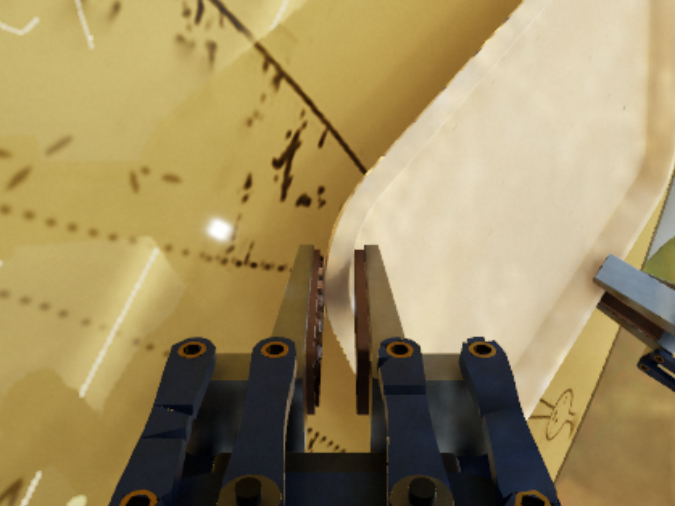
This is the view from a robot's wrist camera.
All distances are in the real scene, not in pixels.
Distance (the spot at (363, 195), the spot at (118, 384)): 4.0 in
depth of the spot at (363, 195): 7.8 in
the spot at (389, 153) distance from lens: 8.1 in
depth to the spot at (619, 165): 16.6 in
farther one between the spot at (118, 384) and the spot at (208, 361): the spot at (118, 384)
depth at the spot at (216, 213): 9.0 in
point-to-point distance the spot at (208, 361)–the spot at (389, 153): 3.6 in
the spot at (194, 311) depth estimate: 9.2 in
